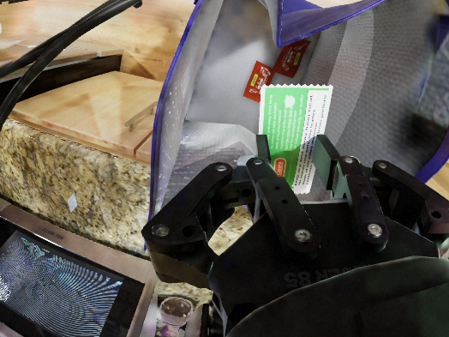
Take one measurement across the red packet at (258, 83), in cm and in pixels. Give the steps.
Real size ≈ 7.9 cm
Edges: (251, 100), (266, 65)
Size in the image = √((266 - 251)² + (100 - 65)²) = 38 px
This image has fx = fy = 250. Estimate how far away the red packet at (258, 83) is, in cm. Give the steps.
Depth = focal length × real size / size in the image = 250 × 7.9 / 38 = 52.0 cm
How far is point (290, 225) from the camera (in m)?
0.079
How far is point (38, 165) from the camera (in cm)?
38.3
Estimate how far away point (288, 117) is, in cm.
15.3
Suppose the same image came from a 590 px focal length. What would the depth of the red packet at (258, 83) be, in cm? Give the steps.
Depth = focal length × real size / size in the image = 590 × 7.9 / 38 = 122.7 cm
